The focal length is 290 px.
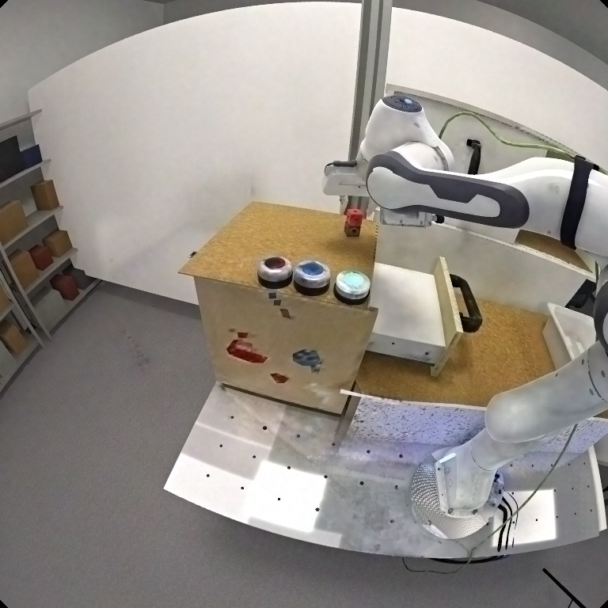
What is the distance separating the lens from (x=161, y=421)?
1.52 meters

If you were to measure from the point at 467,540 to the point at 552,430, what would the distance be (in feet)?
1.41

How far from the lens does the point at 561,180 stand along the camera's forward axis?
231mm

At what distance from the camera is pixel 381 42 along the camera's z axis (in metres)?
0.52

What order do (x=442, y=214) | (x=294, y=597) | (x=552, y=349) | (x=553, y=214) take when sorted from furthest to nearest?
1. (x=294, y=597)
2. (x=552, y=349)
3. (x=442, y=214)
4. (x=553, y=214)

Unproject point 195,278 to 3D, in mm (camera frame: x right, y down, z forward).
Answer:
(-232, -55, 593)

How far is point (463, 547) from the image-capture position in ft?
1.61

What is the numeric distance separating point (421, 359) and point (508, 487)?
53.5cm

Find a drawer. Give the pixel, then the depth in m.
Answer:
(408, 309), 0.702 m

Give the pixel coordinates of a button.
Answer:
(341, 292)

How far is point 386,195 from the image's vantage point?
1.321 ft

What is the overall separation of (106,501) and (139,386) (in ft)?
2.64

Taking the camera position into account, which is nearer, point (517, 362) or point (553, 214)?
point (553, 214)

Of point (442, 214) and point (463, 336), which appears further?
point (463, 336)

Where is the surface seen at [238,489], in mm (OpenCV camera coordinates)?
(-166, 472, 628)

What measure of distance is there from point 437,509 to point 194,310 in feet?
7.07

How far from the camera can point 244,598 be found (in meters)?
0.84

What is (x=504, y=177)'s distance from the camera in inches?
10.84

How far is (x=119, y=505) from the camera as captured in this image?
3.571 ft
